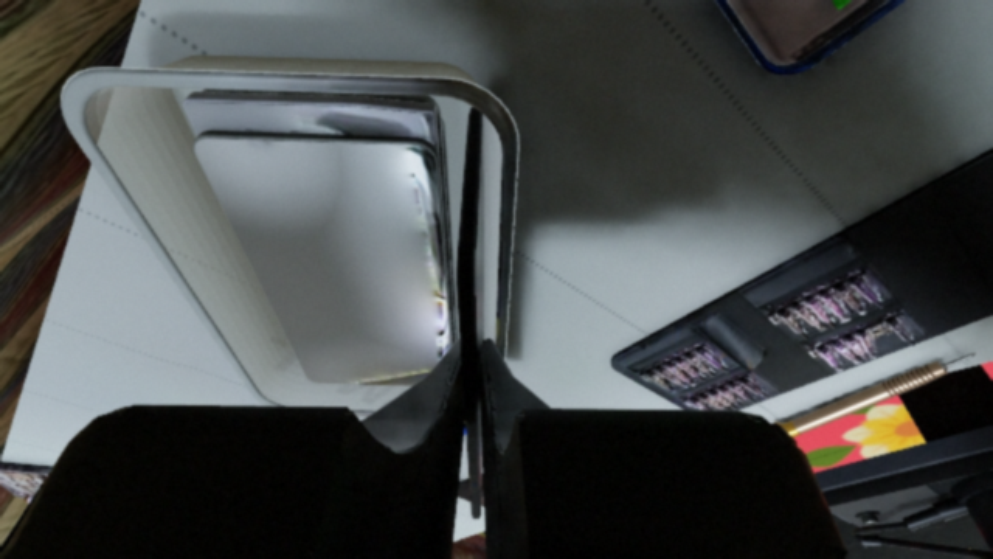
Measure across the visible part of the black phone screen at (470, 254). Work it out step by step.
True size ≈ 12.4 cm
Opposite edges: (470, 111), (470, 484)
Apparent size = 484 − 111 = 373 px
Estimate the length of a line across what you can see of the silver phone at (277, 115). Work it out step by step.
True size ≈ 7.1 cm
Opposite edges: (184, 108), (437, 127)
Apparent size = √((437 − 184)² + (127 − 108)²) = 254 px
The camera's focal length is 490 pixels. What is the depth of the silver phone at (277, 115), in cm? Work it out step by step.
Depth = focal length × true size ÷ apparent size = 490 × 7.1 ÷ 254 = 13.7 cm
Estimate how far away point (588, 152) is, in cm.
17.2
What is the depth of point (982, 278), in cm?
21.2
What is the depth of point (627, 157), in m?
0.17
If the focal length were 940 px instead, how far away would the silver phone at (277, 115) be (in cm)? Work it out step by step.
Depth = focal length × true size ÷ apparent size = 940 × 7.1 ÷ 254 = 26.3 cm
